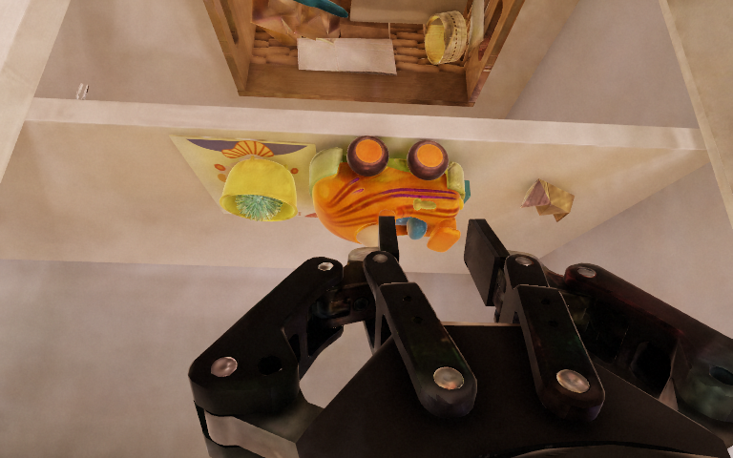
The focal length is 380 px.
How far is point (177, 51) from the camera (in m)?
0.564
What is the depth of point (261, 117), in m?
0.269
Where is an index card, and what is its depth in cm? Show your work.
Pixel: (318, 58)
Opposite edges: (298, 54), (394, 57)
Size in pixels = √((394 - 298)² + (57 - 54)²) = 96 px
Actual size ≈ 12.1 cm
Distance = focal length × actual size / size in pixels = 380 × 12.1 / 96 = 47.9 cm
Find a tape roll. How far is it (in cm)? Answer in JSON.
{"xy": [455, 42], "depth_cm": 42.8}
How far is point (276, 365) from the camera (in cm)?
8.7
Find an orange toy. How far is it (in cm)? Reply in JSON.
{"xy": [389, 190], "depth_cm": 26.7}
